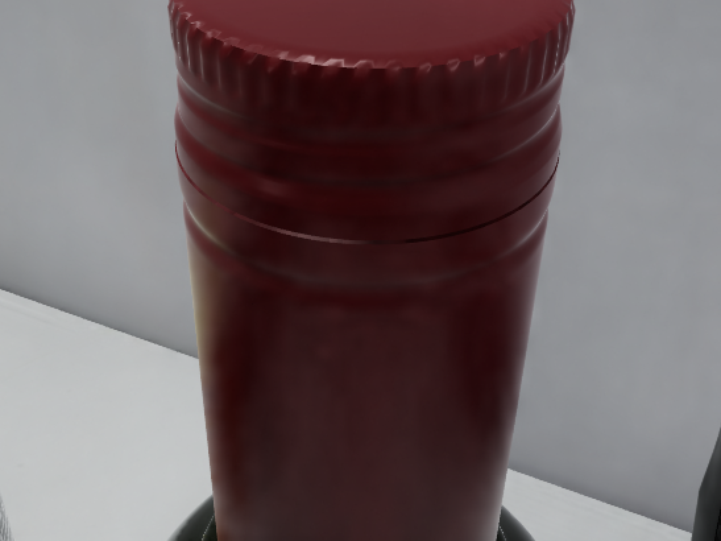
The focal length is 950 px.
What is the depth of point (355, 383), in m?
0.07
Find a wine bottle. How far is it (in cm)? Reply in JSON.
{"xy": [393, 400], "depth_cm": 7.1}
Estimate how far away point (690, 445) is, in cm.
29.5
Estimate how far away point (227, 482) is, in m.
0.09
